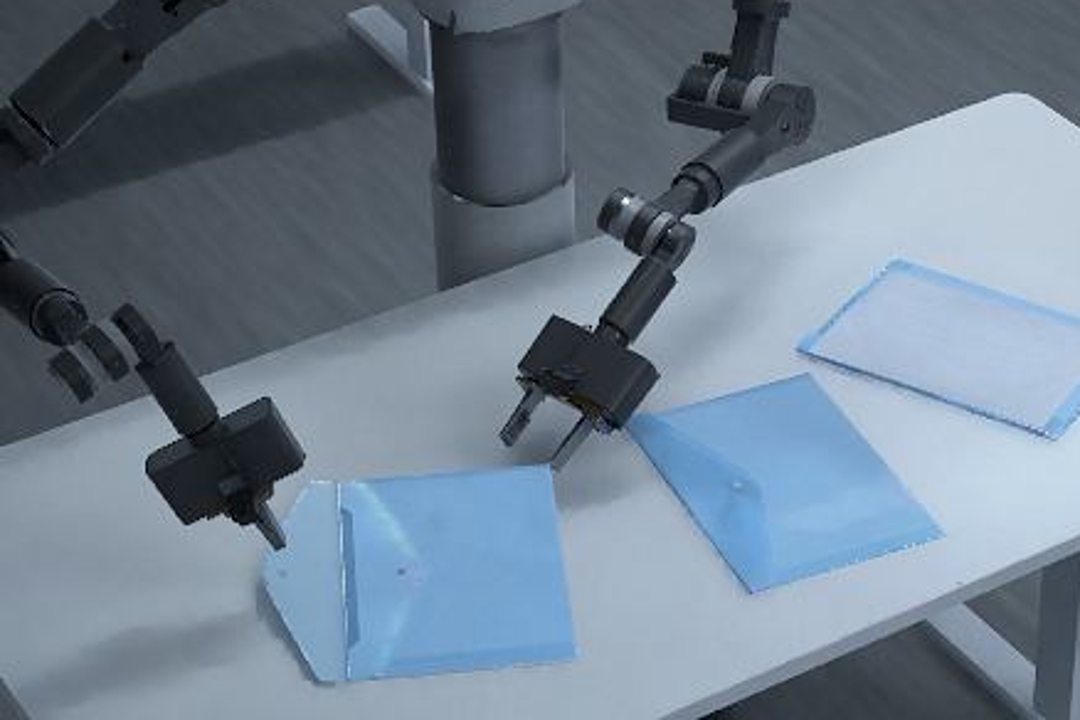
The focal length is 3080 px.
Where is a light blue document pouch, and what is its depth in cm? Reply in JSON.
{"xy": [457, 580], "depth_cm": 327.8}
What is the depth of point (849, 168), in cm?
396.1
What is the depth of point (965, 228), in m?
3.839
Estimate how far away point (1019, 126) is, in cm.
403.9
